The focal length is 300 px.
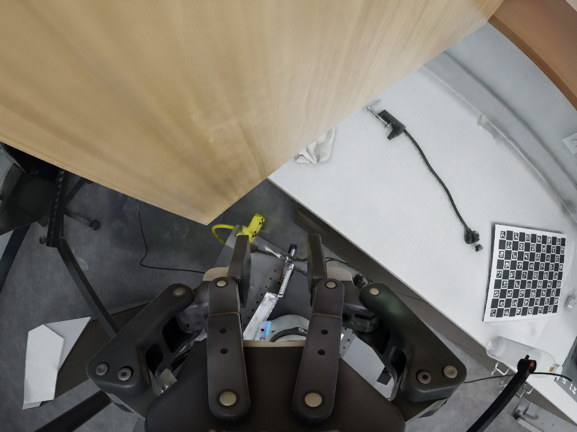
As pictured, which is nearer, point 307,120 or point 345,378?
point 345,378

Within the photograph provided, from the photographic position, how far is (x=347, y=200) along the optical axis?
0.76 m

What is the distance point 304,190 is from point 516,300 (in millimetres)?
762

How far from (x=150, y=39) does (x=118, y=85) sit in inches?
0.61

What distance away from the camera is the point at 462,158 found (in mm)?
783

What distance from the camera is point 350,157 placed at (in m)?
0.78

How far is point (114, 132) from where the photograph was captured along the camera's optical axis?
8.1cm

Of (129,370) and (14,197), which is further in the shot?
(14,197)

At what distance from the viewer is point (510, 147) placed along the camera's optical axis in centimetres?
79.2

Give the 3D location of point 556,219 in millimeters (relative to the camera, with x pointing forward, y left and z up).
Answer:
(761, -976, -13)

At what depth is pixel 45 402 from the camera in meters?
0.80

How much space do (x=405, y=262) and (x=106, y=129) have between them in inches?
30.59

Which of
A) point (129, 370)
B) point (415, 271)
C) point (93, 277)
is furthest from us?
point (93, 277)

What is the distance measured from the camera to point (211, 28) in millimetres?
72

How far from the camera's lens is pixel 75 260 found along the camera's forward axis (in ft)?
1.72

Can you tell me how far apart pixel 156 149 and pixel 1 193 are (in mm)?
1951

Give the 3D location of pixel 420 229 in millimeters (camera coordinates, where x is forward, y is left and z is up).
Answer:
(754, -362, -36)
